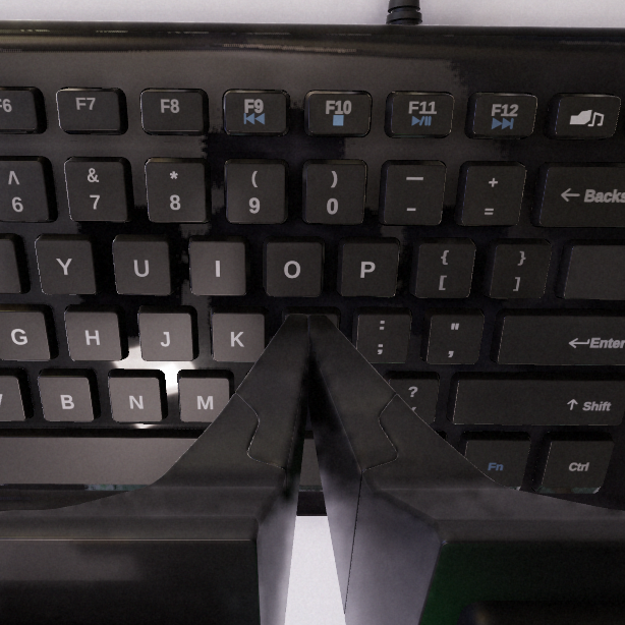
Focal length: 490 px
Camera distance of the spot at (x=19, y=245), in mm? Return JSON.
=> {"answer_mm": 119}
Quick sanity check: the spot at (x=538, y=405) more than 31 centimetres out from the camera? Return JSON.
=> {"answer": false}
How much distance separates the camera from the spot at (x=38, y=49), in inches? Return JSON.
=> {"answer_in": 4.1}
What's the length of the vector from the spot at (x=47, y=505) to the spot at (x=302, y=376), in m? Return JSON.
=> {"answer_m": 0.113}
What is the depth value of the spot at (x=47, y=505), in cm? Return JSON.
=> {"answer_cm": 15.1}
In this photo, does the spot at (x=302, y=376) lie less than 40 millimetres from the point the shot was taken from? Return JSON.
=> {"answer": false}
